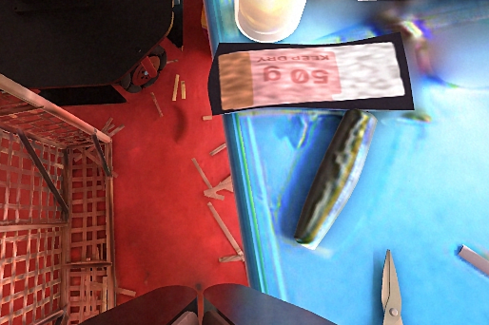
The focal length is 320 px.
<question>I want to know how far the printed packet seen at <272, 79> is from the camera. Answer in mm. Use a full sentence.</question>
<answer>The camera is separated from the printed packet seen at <272, 79> by 325 millimeters.</answer>
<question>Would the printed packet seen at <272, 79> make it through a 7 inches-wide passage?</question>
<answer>yes</answer>
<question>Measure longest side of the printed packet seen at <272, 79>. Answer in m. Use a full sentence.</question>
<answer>Measured end to end, the printed packet seen at <272, 79> is approximately 0.210 meters.</answer>
